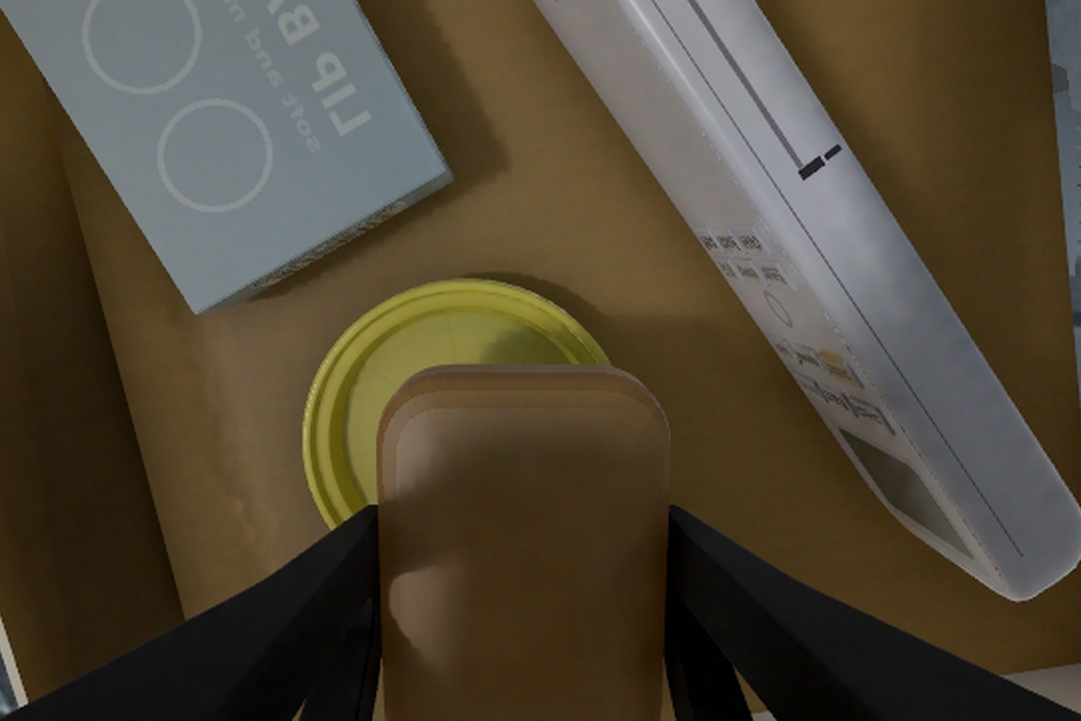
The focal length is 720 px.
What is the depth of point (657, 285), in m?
0.14
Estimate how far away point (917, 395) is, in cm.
9.7
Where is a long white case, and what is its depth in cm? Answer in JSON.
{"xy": [687, 73], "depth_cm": 9.0}
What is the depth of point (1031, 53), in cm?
12.5
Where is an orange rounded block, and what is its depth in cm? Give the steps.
Location: (501, 557)
Edge pixels: (378, 542), (668, 542)
Size in the image = 668 - 378 = 290 px
Real size ≈ 4.1 cm
Distance = focal length × real size / size in the image = 720 × 4.1 / 290 = 10.2 cm
